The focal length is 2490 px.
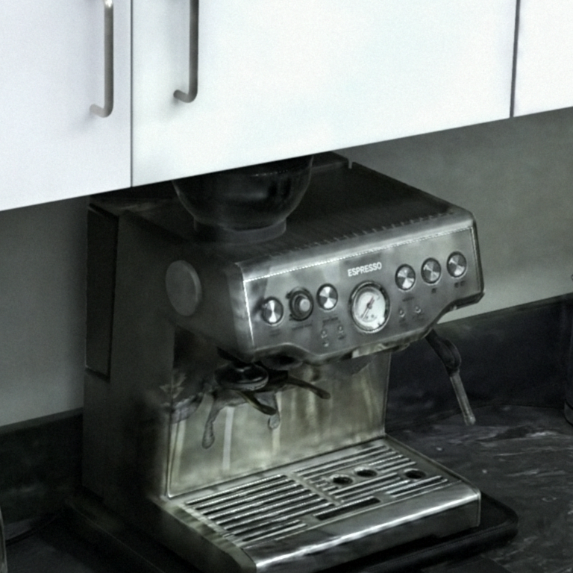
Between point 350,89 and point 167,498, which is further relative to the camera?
point 167,498

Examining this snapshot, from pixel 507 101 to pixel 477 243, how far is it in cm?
15.2

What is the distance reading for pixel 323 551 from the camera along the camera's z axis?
2.353m

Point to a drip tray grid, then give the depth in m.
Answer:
(381, 477), 2.483 m

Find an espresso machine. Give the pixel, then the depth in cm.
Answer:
(348,274), 230.5 cm

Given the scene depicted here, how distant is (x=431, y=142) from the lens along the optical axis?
2704 millimetres

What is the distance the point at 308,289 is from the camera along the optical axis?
7.475 feet

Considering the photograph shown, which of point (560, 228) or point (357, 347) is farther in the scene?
point (560, 228)

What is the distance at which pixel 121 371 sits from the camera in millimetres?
2421

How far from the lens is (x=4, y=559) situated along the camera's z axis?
2.323 meters

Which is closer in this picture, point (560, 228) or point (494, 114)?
point (494, 114)

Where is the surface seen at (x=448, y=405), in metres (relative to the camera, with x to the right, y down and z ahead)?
(0.183, 0.135, 2.819)

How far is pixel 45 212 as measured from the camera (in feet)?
8.041

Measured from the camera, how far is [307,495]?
8.003 feet

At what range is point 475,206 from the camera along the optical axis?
2.769 metres

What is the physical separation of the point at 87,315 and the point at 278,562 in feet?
1.070

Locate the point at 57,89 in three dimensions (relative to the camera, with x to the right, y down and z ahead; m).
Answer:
(-0.187, -0.161, 2.041)

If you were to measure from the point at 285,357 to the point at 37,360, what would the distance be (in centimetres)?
29.5

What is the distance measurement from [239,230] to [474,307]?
22.56 inches
